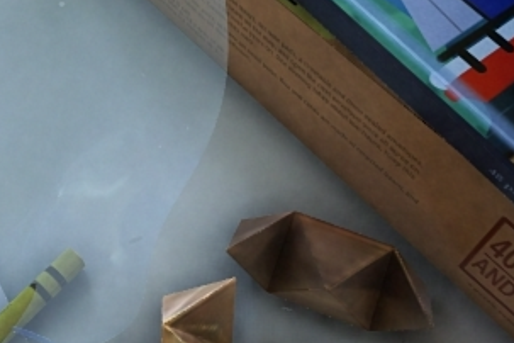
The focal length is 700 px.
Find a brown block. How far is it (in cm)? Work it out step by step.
Position in the image: (321, 274)
Endpoints: (234, 233), (430, 307)
Apparent size = sqrt((430 - 234)^2 + (307 - 233)^2) = 210 px
Real size ≈ 6.1 cm
Depth = focal length * real size / apparent size = 700 * 6.1 / 210 = 20.3 cm
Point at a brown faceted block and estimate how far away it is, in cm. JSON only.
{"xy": [187, 321], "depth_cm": 20.1}
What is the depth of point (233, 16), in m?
0.24
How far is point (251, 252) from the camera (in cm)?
21.4
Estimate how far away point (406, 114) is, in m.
0.20
